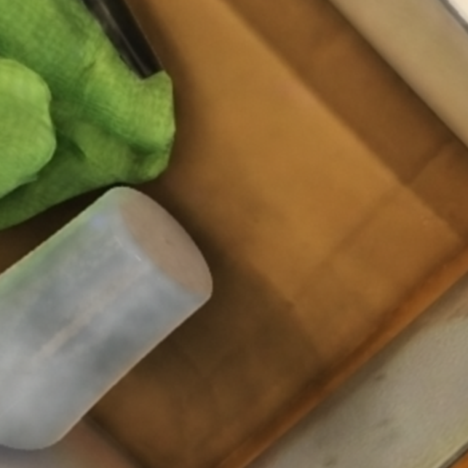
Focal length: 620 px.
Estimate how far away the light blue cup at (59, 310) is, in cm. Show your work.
Physical span: about 4.1 cm
Edges: (14, 263), (121, 376)
Span in the image = sqrt((121 - 14)^2 + (376 - 263)^2) = 156 px
Distance = focal length * physical span / span in the image = 620 * 4.1 / 156 = 16.3 cm
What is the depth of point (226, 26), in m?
0.167
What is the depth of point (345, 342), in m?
0.189
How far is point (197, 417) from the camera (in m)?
0.206
